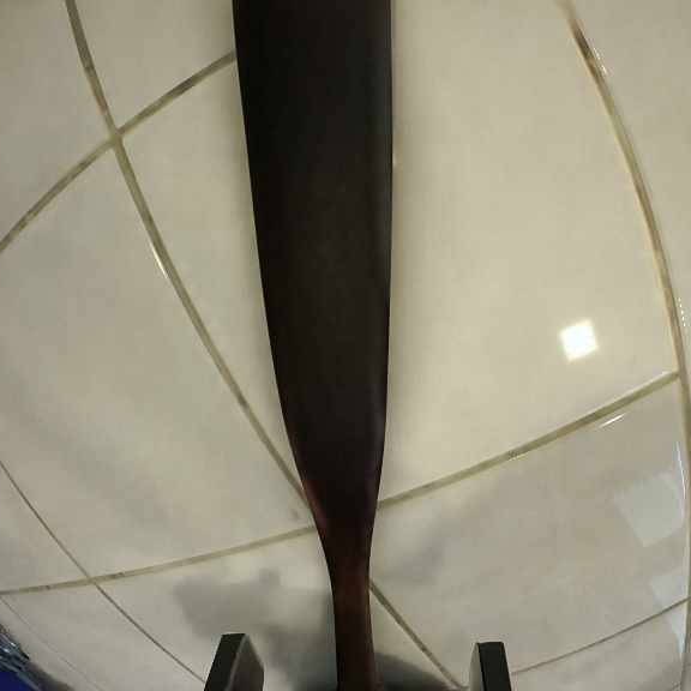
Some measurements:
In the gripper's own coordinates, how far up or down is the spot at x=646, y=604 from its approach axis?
The up/down move of the end effector in its own frame that lines it up with the spot at x=646, y=604 is 3.1 centimetres down.
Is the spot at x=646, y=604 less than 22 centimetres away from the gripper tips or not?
yes
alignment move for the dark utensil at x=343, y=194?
Jog 0.1 centimetres to the left and 10.7 centimetres up.
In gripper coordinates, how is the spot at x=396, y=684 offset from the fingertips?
Should be 0.8 centimetres to the right, 7.0 centimetres down and 2.3 centimetres forward.
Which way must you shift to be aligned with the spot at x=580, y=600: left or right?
From what I can see, right.
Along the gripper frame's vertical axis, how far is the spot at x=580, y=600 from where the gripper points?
The TCP, moving up or down in the gripper's frame to center on the spot at x=580, y=600, needs to go 1.9 centimetres down.
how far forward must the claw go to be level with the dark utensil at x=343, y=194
1.9 centimetres from the fingertips.
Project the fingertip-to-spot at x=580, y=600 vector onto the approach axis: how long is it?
2.5 centimetres forward.
